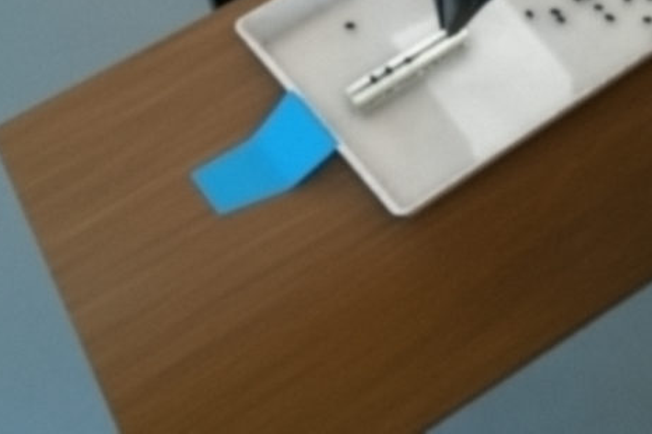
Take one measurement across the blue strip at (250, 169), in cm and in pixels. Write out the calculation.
True size ≈ 11.5 cm
Edge pixels: (211, 201), (318, 116)
Apparent size = √((318 - 211)² + (201 - 116)²) = 137 px
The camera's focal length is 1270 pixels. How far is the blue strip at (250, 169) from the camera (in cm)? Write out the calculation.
Distance from the camera = focal length × true size / apparent size = 1270 × 11.5 / 137 = 106.6 cm
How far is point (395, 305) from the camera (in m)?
0.988
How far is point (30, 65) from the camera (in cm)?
216.8
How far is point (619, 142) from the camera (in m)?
1.065
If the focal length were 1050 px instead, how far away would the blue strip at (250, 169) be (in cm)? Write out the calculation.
Distance from the camera = focal length × true size / apparent size = 1050 × 11.5 / 137 = 88.1 cm
